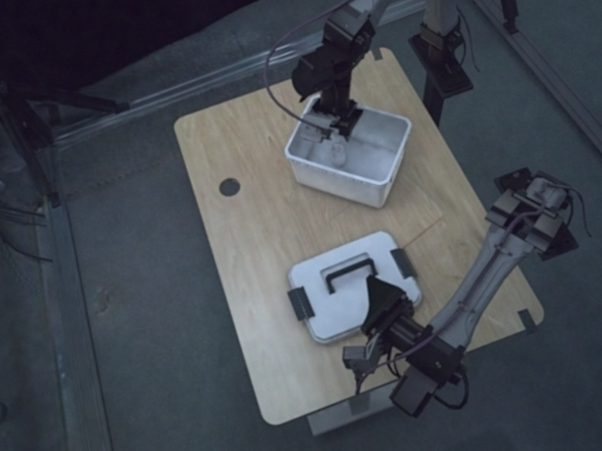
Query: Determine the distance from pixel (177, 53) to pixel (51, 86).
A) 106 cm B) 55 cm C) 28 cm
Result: B)
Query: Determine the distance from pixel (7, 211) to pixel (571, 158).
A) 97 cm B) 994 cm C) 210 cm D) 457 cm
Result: C)
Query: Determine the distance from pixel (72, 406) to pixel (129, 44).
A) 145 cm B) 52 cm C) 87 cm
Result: A)
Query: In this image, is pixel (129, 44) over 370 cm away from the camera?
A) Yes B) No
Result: B)
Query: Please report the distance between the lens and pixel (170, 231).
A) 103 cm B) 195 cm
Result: B)
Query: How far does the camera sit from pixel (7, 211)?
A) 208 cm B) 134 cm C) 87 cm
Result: A)
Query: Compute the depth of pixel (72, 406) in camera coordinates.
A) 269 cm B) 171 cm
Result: B)
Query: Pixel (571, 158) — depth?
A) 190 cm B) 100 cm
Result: A)
